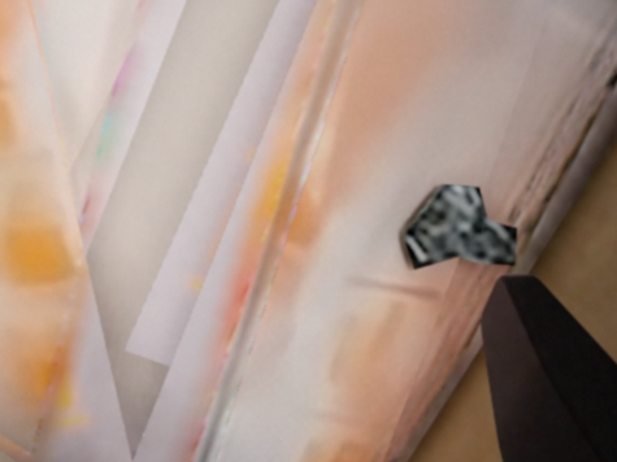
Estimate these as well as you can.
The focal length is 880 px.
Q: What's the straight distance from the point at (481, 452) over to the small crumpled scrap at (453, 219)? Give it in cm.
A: 6.1 centimetres
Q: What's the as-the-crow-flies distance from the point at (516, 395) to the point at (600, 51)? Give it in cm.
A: 14.8 centimetres
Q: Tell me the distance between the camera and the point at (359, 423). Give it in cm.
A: 25.6 centimetres
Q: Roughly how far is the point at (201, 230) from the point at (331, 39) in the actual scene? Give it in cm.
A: 6.1 centimetres
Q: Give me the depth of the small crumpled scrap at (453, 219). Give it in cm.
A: 23.0 centimetres
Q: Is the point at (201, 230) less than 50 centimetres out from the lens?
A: yes
